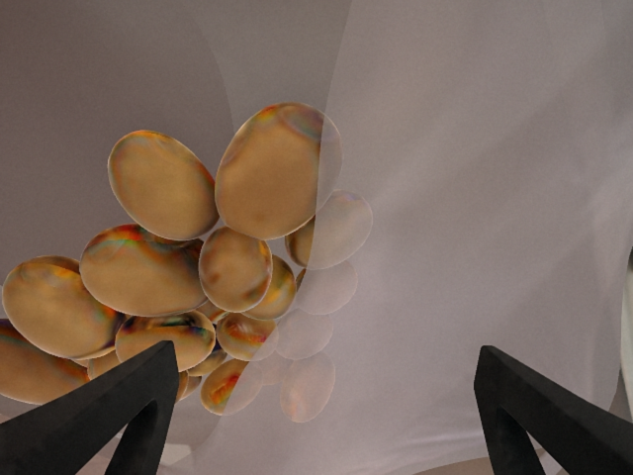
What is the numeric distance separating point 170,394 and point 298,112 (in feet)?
0.42

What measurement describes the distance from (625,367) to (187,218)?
1.349ft

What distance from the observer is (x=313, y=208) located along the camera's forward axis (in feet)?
0.71

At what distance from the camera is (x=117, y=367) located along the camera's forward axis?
93 mm

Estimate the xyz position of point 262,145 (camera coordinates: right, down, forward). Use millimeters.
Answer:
(-24, -40, 194)

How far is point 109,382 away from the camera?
0.09m

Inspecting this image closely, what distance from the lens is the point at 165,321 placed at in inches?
10.23

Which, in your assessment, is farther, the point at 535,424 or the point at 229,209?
the point at 229,209

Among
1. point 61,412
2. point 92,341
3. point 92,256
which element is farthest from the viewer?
point 92,341

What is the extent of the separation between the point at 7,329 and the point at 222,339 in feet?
0.49

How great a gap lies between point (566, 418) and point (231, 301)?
18.4 cm

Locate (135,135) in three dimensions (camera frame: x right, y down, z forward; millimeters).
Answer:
(-84, -47, 206)

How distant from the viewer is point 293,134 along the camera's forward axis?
0.19 m

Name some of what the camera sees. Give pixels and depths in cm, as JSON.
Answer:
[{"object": "potato", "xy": [171, 179], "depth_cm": 21.0}]

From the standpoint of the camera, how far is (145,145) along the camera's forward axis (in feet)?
0.67

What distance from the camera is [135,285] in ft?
0.78

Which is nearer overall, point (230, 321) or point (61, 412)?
point (61, 412)

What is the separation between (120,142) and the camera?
0.21 m
